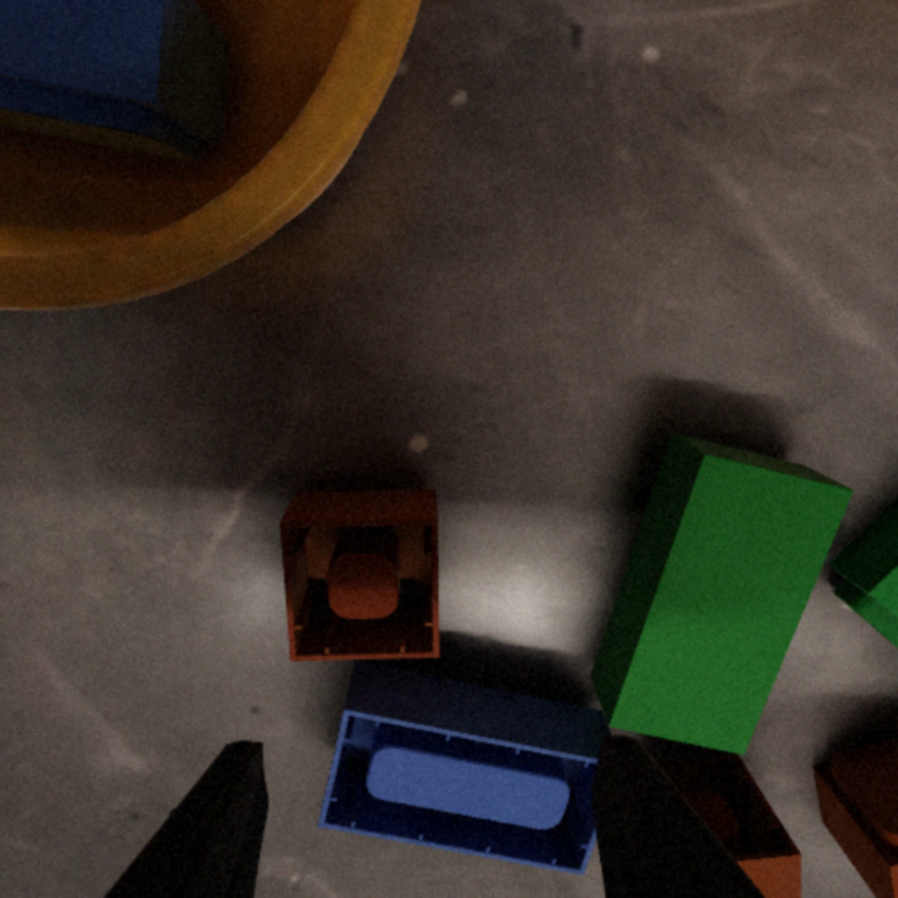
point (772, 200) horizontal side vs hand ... right
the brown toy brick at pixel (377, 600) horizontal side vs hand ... left
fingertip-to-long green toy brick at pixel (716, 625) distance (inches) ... 3
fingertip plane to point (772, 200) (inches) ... 3
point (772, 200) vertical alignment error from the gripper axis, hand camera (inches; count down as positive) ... -3
